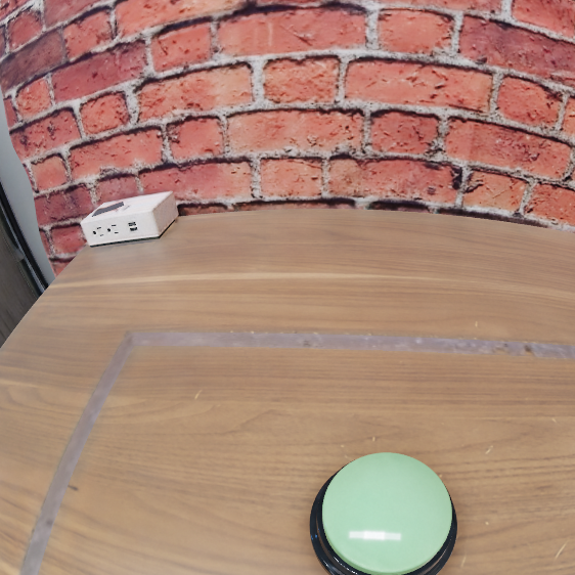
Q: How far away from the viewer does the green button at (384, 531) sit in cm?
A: 14.7 cm
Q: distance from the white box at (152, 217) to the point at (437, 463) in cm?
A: 46.6 cm
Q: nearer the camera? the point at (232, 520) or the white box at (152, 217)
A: the point at (232, 520)
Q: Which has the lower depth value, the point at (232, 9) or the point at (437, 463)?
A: the point at (437, 463)
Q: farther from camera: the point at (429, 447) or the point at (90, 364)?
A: the point at (90, 364)
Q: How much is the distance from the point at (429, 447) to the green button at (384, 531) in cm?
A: 9.1 cm
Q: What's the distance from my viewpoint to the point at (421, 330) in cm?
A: 31.5 cm
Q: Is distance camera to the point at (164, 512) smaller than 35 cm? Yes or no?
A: yes
